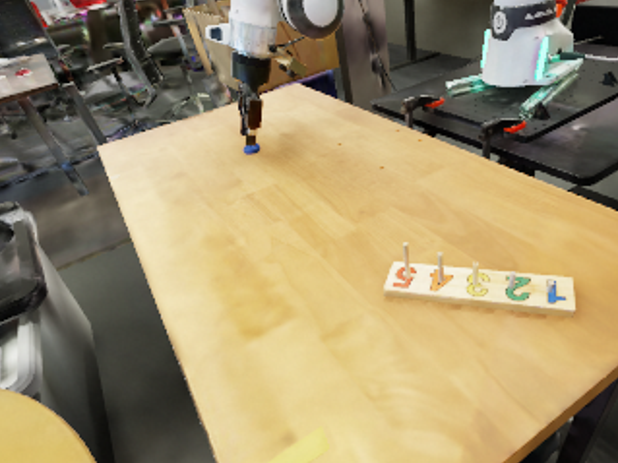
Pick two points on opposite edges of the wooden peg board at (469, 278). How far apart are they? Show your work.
Actual size ≈ 21.3 cm
Edges: (391, 269), (573, 291)
Size in the image = √((573 - 391)² + (291 - 269)²) = 183 px
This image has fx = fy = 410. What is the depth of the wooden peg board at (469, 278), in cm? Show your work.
Distance = focal length · actual size / size in the image = 410 · 21.3 / 183 = 47.7 cm
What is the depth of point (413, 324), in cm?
47.1
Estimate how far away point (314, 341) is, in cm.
47.0
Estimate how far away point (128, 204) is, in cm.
79.9
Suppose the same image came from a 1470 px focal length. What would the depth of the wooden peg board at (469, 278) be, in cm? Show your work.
Distance = focal length · actual size / size in the image = 1470 · 21.3 / 183 = 171.1 cm
